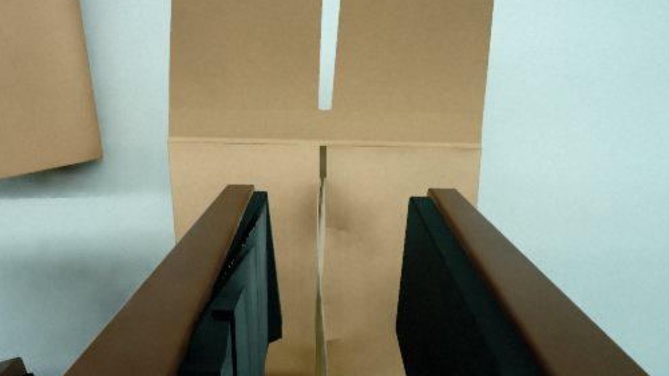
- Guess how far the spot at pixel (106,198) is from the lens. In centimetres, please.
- 20.8 cm
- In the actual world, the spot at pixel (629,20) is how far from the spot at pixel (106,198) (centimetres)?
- 26.5 cm
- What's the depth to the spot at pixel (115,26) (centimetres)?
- 19.3 cm
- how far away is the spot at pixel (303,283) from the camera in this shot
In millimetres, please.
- 133 mm
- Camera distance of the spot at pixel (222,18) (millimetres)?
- 94 mm
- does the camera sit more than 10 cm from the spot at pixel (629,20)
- yes
